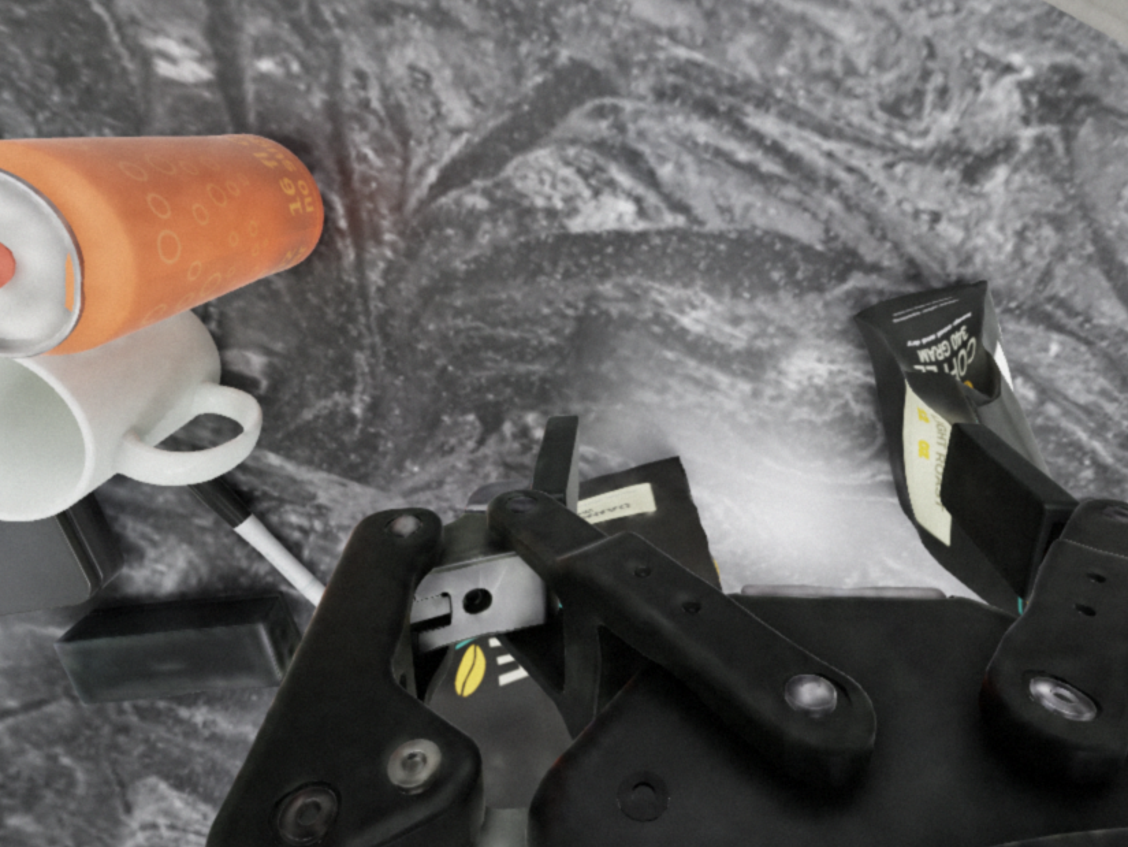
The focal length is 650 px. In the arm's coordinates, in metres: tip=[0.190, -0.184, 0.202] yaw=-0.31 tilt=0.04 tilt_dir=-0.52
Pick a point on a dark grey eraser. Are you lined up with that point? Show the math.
Dark grey eraser: pixel (95, 667)
Going straight down, the gripper lands at: (676, 278)
Gap right in the picture: about -0.337 m
Gap up in the picture: about -0.229 m
Picture right, in the arm's axes = (cos(yaw), sin(yaw)) = (cos(-0.31), sin(-0.31)) = (0.952, -0.305)
Picture up, in the arm's axes = (-sin(yaw), cos(yaw)) = (0.305, 0.952)
Move = gap right * picture right + gap up * picture up = -0.337 * (0.952, -0.305) + (-0.229) * (0.305, 0.952) = (-0.391, -0.115) m
Target = tip + move = (0.190, -0.184) + (-0.391, -0.115) = (-0.201, -0.299) m
Length of the move = sqrt((-0.391)^2 + (-0.115)^2) = 0.408 m
Lined up (within 0.02 m)? 0.408 >= 0.02, so no
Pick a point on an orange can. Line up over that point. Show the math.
Orange can: pixel (63, 222)
Going straight down, the gripper lands at: (676, 278)
Gap right in the picture: about -0.184 m
Gap up in the picture: about 0.048 m
Picture right, in the arm's axes = (cos(yaw), sin(yaw)) = (cos(-0.31), sin(-0.31)) = (0.952, -0.305)
Picture up, in the arm's axes = (-sin(yaw), cos(yaw)) = (0.305, 0.952)
Move = gap right * picture right + gap up * picture up = -0.184 * (0.952, -0.305) + 0.048 * (0.305, 0.952) = (-0.161, 0.102) m
Target = tip + move = (0.190, -0.184) + (-0.161, 0.102) = (0.029, -0.082) m
Length of the move = sqrt((-0.161)^2 + 0.102^2) = 0.191 m
Lined up already (within 0.02 m)? 0.191 >= 0.02, so no
